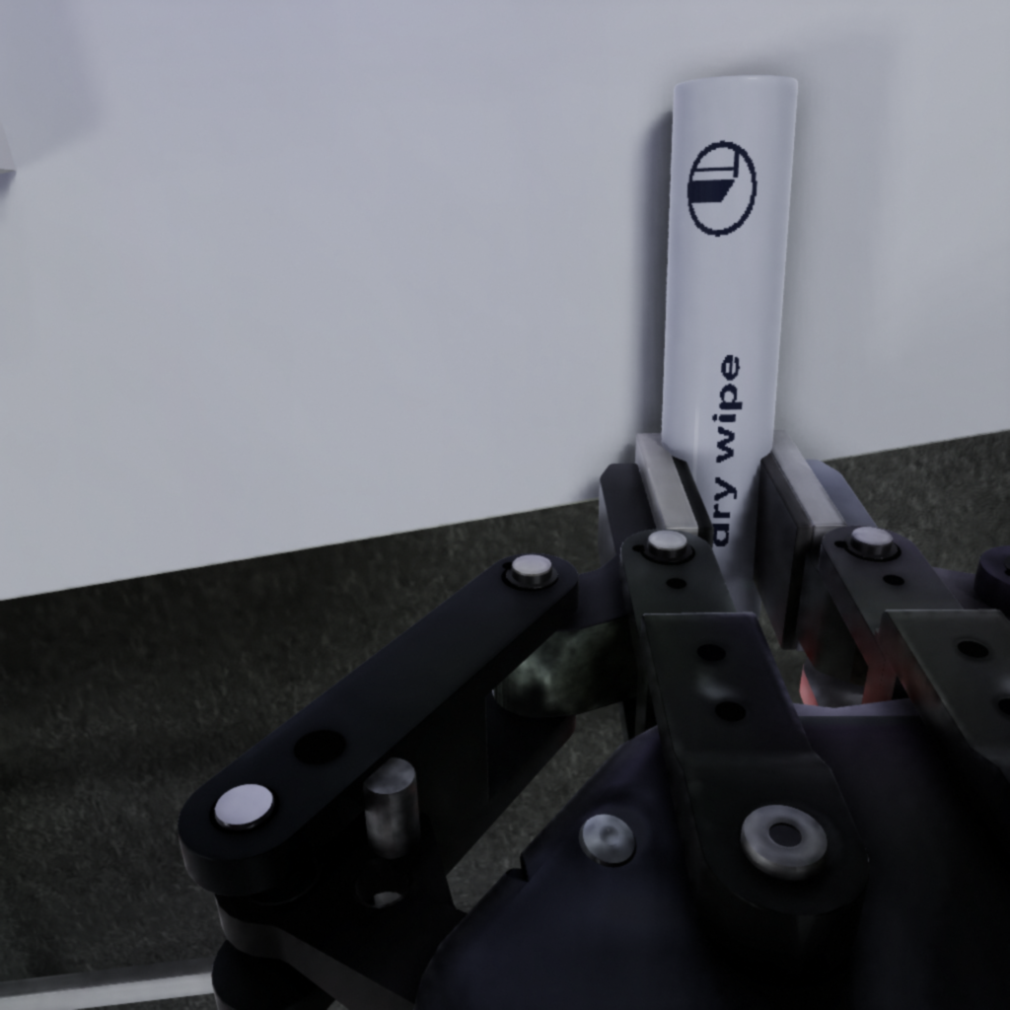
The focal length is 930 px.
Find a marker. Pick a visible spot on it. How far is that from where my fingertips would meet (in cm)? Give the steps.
Where the fingertips would meet: at (707, 482), depth ≈ 16.9 cm
Marker: at (721, 214), depth ≈ 14.1 cm
Forward = object depth - fingertip depth = 14.1 - 16.9 = -2.8 cm
Right of the fingertips ≈ -0.4 cm
Down from the fingertips ≈ -4.0 cm
Distance = √(forward² + right² + down²) = √((-2.8)² + (-0.4)² + (-4.0)²) = 4.9 cm
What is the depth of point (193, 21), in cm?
15.2
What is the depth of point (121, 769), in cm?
106.2
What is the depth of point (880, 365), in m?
0.165
